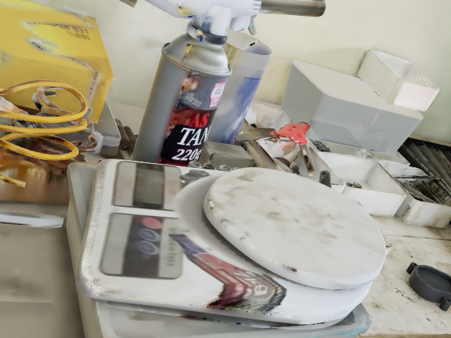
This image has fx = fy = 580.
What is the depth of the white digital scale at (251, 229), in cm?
45.0
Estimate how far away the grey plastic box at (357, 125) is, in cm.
88.8
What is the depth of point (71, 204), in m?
0.51
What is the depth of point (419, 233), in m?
0.80
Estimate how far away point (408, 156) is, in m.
0.96
